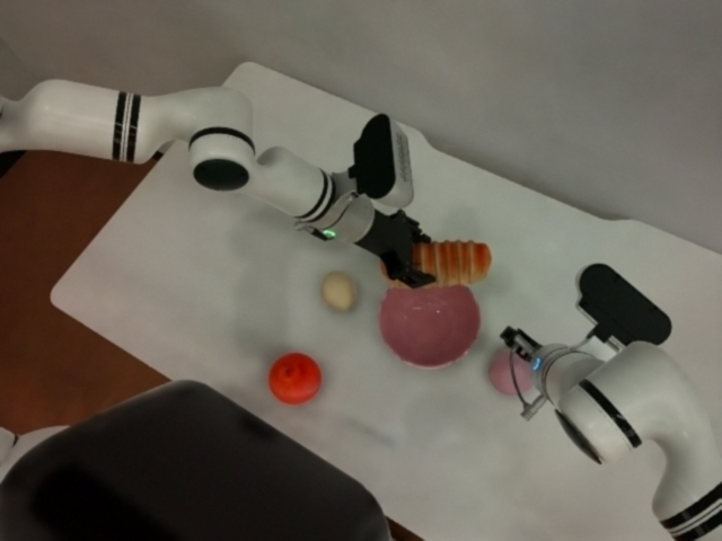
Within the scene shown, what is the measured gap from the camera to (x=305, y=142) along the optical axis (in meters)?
1.09

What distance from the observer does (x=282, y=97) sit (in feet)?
3.74

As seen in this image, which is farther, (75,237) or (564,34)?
(75,237)

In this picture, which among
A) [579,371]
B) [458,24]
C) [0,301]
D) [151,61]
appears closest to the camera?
[579,371]

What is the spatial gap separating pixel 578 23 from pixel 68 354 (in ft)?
5.39

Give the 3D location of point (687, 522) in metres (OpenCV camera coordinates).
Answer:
(0.209, 0.162, 0.376)

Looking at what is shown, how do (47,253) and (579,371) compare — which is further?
(47,253)

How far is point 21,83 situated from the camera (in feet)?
6.50

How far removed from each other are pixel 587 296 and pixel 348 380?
0.44 meters

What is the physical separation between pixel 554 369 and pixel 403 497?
393mm

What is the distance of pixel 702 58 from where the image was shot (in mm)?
671

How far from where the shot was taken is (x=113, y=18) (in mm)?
1350

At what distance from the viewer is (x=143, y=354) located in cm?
94.3

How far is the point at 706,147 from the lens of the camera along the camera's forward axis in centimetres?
77.0

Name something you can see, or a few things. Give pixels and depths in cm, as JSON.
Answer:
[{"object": "red round fruit", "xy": [298, 374], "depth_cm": 83.2}, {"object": "beige lumpy ball", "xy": [343, 289], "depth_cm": 90.6}, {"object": "orange striped bread", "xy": [437, 263], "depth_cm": 75.6}]

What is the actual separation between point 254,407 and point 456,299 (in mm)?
349

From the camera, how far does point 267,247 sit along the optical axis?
100.5cm

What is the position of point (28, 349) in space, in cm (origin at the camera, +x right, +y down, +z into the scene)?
(-100.5, 24.1, 177.6)
